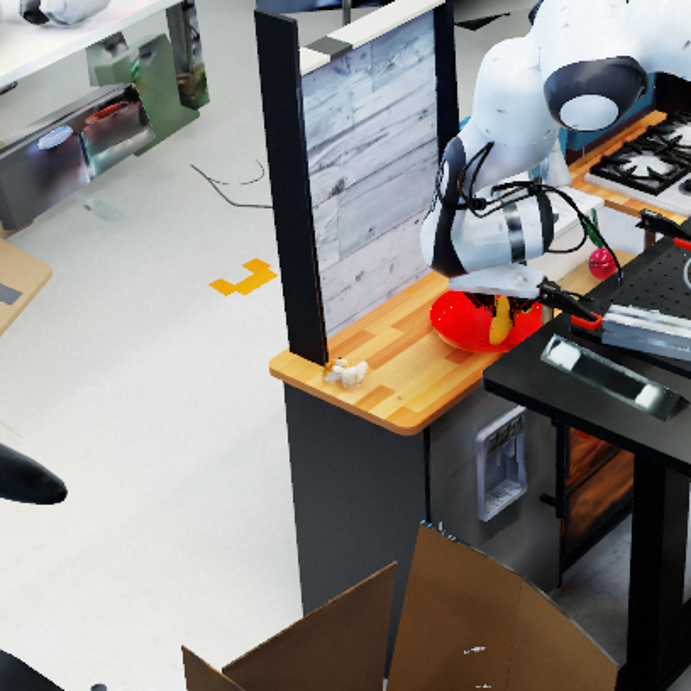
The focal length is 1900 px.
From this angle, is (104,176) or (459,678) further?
(104,176)

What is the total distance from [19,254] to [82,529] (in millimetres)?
1000

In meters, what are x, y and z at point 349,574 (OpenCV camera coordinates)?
(0.007, 0.363, 3.016)

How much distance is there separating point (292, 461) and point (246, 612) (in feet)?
1.26

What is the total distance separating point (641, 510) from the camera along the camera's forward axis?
2839mm

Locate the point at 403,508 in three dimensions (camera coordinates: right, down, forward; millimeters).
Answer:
(87, 244, 2845)

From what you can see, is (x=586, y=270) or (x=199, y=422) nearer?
(x=586, y=270)

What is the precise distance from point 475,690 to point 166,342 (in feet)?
4.49

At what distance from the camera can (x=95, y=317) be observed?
4060 millimetres

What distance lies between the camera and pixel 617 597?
3211mm

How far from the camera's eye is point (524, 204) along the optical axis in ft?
8.42

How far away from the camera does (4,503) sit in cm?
353.7

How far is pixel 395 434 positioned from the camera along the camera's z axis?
109.42 inches

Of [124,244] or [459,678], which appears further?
[124,244]

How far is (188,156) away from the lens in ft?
15.27

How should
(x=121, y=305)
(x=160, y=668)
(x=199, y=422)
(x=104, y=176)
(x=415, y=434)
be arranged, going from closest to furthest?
(x=415, y=434) < (x=160, y=668) < (x=199, y=422) < (x=121, y=305) < (x=104, y=176)

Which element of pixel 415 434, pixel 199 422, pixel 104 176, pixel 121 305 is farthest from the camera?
pixel 104 176

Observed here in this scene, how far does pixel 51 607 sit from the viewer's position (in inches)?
129.35

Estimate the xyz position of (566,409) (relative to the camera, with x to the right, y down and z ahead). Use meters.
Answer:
(0.287, 0.082, 2.459)

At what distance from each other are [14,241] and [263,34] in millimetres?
1895

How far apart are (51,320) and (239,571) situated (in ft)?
3.15

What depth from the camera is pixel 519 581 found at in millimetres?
2693

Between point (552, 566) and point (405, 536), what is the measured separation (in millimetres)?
402
